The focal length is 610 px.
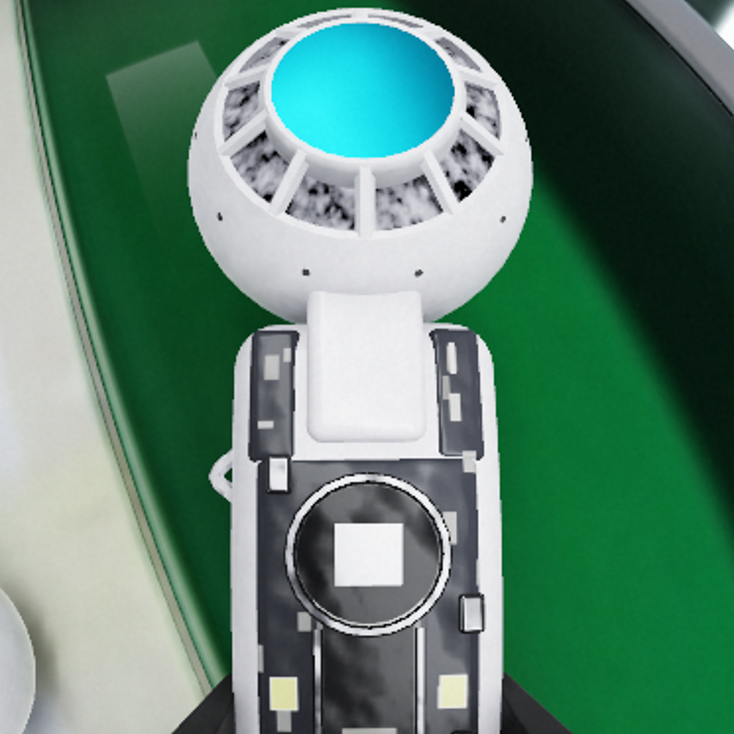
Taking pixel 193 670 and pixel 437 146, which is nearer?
pixel 437 146

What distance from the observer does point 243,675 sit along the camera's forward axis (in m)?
0.083

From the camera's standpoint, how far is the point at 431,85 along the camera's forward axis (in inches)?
3.45

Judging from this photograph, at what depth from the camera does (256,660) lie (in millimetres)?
83

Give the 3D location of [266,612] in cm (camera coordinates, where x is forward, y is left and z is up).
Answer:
(8.4, 1.5, -3.6)

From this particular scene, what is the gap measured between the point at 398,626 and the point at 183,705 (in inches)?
4.01

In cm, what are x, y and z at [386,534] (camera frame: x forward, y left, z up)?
(8.7, -0.3, -2.5)

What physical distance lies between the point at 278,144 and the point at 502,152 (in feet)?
0.115

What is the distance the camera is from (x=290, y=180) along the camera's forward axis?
88 millimetres

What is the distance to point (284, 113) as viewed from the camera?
8.6 cm

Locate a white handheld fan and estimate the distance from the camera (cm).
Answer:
(372,223), 9.0 cm

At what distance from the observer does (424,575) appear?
8.7 cm

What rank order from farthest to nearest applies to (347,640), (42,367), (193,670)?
1. (42,367)
2. (193,670)
3. (347,640)

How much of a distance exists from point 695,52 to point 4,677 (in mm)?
404

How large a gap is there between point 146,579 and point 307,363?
0.104m

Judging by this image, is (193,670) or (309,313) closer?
(309,313)

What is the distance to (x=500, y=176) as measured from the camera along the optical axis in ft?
0.307

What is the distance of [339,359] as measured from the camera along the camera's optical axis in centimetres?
9.4
